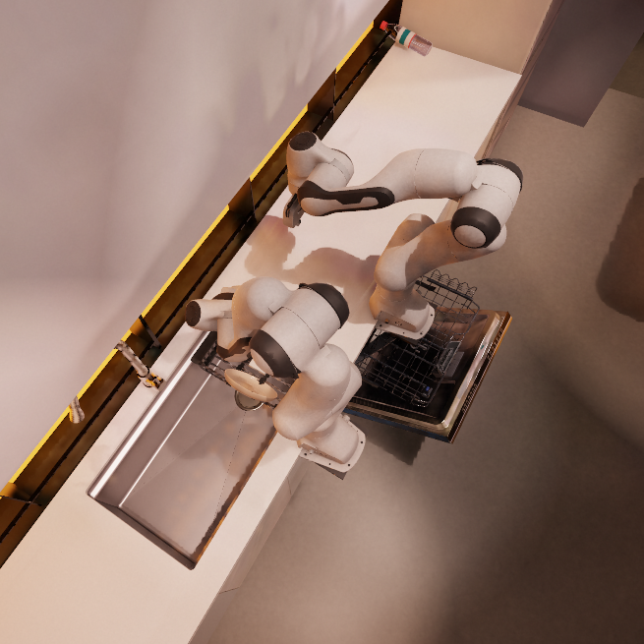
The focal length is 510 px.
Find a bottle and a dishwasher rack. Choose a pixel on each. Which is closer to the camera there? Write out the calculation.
Bottle: pixel (398, 36), depth ~ 220.5 cm
Dishwasher rack: pixel (369, 351), depth ~ 198.3 cm
Compare the depths: 198.3 < 220.5
Closer: dishwasher rack
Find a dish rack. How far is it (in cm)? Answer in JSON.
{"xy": [204, 351], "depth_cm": 172.6}
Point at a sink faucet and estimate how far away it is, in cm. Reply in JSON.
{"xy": [158, 381], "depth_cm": 156.2}
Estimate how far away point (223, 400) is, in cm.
185.9
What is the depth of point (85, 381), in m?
0.879
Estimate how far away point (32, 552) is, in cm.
146.0
